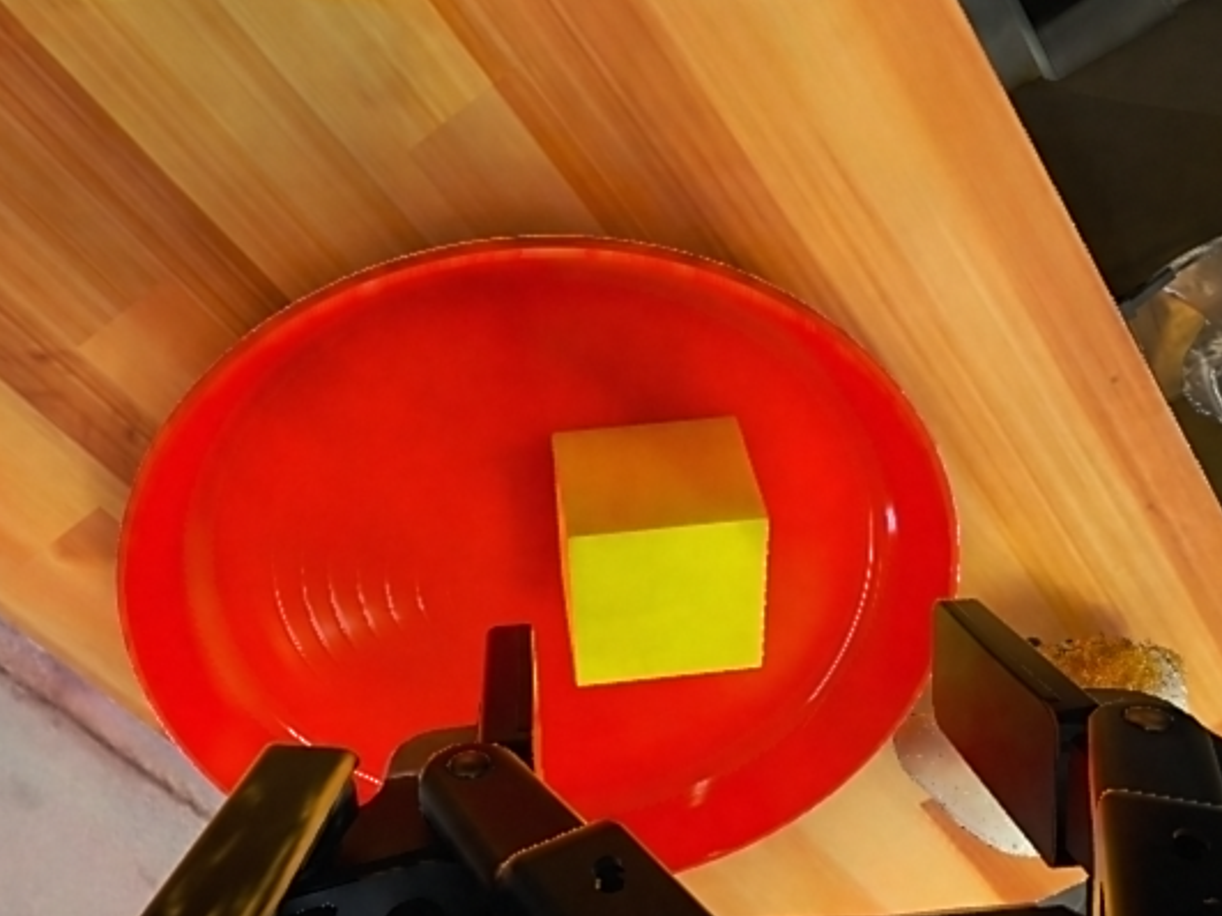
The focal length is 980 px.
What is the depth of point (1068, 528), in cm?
23.5
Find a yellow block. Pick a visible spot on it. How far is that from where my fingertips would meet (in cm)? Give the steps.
Where the fingertips would meet: at (725, 650), depth: about 16.3 cm
Yellow block: at (643, 592), depth: about 19.9 cm
Forward = object depth - fingertip depth = 19.9 - 16.3 = 3.6 cm
Right of the fingertips: about -1.0 cm
Down from the fingertips: about -0.2 cm
Total distance = sqrt(forward^2 + right^2 + down^2) = sqrt(3.6^2 + (-1.0)^2 + (-0.2)^2) = 3.7 cm
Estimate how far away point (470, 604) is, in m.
0.232
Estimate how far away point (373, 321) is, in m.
0.198
